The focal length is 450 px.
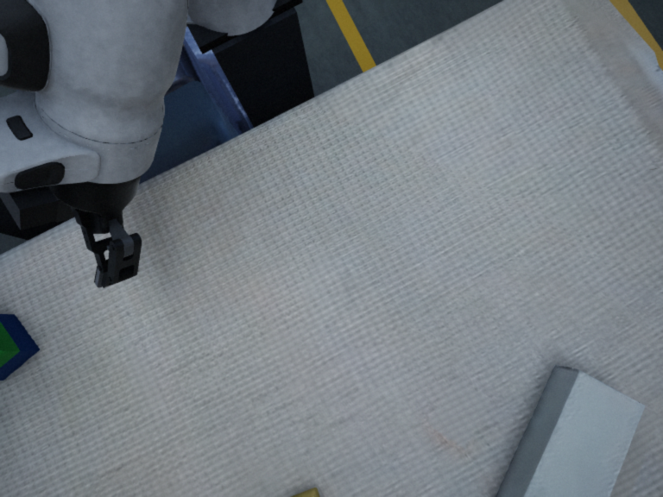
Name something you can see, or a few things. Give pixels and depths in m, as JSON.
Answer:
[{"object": "blue brick", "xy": [24, 355], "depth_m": 0.586}, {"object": "long grey box", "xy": [588, 434], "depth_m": 0.480}]

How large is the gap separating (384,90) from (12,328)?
59.8 centimetres

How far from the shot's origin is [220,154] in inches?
24.89

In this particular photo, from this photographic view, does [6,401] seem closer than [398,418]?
No

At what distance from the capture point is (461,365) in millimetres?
566

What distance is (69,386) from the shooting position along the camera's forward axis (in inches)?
23.44

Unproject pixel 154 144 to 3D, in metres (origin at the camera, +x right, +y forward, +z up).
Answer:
(-0.144, 0.364, 0.085)

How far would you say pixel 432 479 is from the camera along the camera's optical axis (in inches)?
21.46

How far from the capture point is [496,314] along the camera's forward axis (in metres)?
0.573

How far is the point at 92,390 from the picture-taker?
59.3 centimetres

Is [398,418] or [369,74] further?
[369,74]

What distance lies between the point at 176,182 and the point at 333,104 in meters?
0.248

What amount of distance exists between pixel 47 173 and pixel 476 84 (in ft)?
1.780

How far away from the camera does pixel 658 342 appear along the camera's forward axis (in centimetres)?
55.5

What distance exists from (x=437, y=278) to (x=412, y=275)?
3.3cm

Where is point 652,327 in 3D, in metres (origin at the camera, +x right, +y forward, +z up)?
(0.401, 0.558, -0.099)

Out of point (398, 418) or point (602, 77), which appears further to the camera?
point (602, 77)

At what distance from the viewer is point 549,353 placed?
22.09 inches
